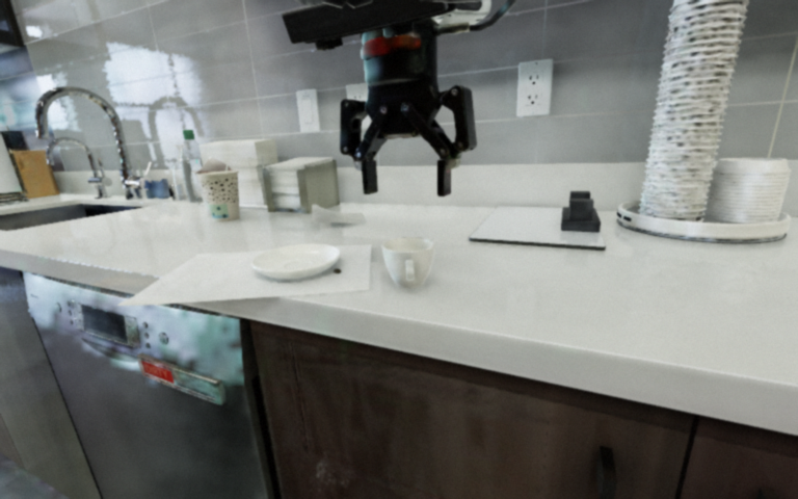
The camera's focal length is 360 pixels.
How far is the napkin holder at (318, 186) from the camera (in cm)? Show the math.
Real size ≈ 10.9 cm
Edges: (299, 169), (304, 213)
Size in the image = √((304 - 299)² + (213 - 169)²) = 44 px
Depth = focal length · real size / size in the image = 360 · 10.9 / 44 = 89.2 cm
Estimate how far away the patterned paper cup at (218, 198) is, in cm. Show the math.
Real size ≈ 11.9 cm
Edges: (217, 171), (220, 222)
Size in the image = √((220 - 217)² + (222 - 171)²) = 51 px
Depth = focal length · real size / size in the image = 360 · 11.9 / 51 = 84.0 cm
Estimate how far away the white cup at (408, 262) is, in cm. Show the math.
Real size ≈ 5.3 cm
Edges: (385, 262), (431, 262)
Size in the image = 431 - 385 = 46 px
Depth = focal length · real size / size in the image = 360 · 5.3 / 46 = 41.5 cm
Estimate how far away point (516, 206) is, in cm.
84.9
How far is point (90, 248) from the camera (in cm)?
65.9
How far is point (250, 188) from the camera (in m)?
1.037
